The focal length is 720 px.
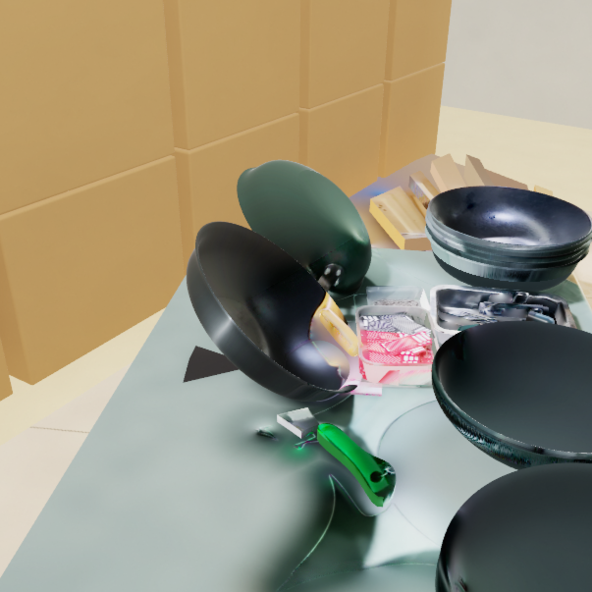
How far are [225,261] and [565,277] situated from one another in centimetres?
65.8

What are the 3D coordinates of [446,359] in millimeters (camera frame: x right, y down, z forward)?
(221, 94, 1036)

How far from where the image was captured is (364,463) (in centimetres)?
91.2

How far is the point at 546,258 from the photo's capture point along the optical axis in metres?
1.298

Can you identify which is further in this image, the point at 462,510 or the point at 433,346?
the point at 433,346

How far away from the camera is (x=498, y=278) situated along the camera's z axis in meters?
1.330

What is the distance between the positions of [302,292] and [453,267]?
32.0cm

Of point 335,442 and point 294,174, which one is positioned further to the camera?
point 294,174

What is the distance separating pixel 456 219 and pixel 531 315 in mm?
335

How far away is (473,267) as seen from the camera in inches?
52.80

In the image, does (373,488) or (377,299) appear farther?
(377,299)

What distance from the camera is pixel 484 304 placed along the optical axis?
1303mm

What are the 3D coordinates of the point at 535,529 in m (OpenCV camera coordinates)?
(0.266, 0.259, 0.772)

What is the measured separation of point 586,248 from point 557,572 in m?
0.780

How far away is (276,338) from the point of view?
1212 mm

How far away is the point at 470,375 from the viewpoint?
1.081 metres

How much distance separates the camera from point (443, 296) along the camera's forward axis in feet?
4.424
